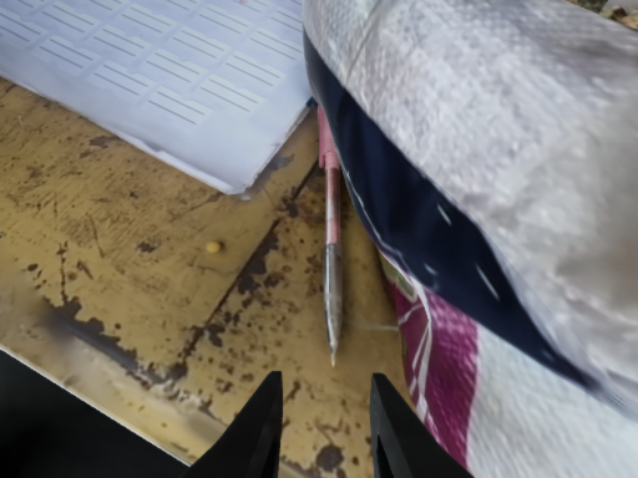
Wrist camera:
<question>Please say if the surface at x=51, y=50 is on the left or right of the tool.
(A) left
(B) right</question>
<answer>A</answer>
<question>Which way must you shift to be aligned with the surface at x=487, y=218: left or right?
(A) left
(B) right</question>
<answer>B</answer>
<question>Which is closer, the surface at x=39, y=225 or the pen at x=329, y=263, to the gripper fingertips?
(A) the surface at x=39, y=225
(B) the pen at x=329, y=263</question>
<answer>B</answer>
<question>To aim straight at the surface at x=51, y=50, how far up or down in the gripper's frame should the gripper travel?
(A) up by 88 millimeters
(B) down by 88 millimeters</question>
<answer>A</answer>
<question>My camera shows the surface at x=487, y=218; should I move up or down in this frame to point straight at it?
(A) up
(B) down</question>
<answer>A</answer>
